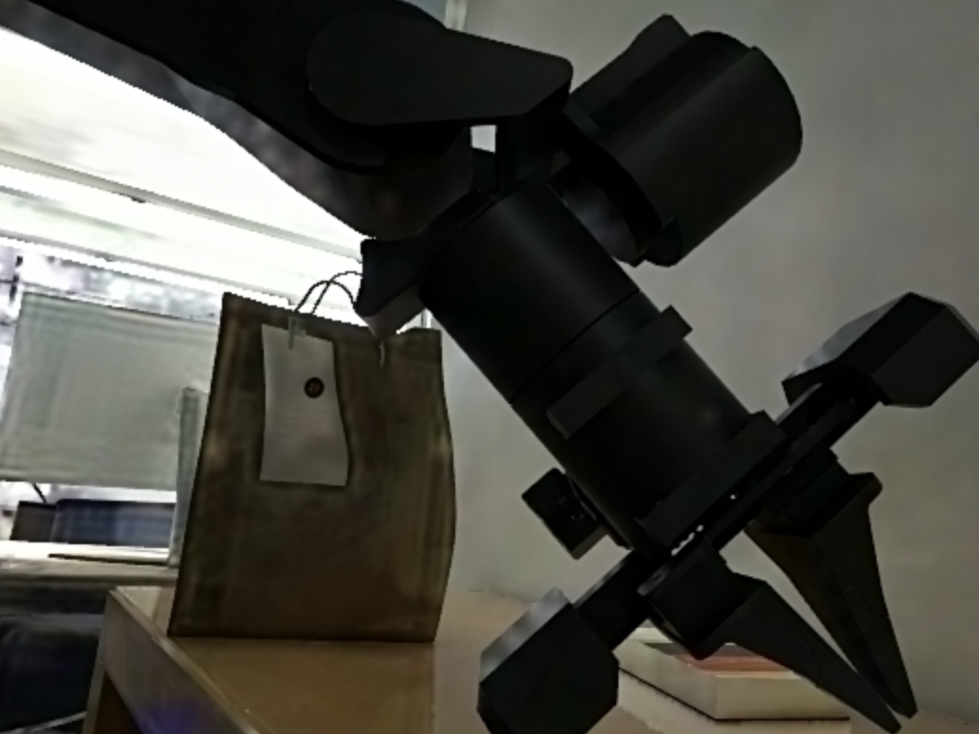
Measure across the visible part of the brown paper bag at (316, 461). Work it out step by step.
Actual size ~ 24.6 cm
Edge pixels: (201, 443), (455, 484)
Apparent size = sqrt((455 - 201)**2 + (484 - 443)**2) = 257 px
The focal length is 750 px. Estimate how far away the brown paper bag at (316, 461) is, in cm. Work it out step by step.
Depth = focal length * actual size / apparent size = 750 * 24.6 / 257 = 71.8 cm
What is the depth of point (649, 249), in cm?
26.4
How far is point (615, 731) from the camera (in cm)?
51.5
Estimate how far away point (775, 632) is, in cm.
21.1
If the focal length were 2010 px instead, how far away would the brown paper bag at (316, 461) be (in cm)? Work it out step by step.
Depth = focal length * actual size / apparent size = 2010 * 24.6 / 257 = 192.4 cm
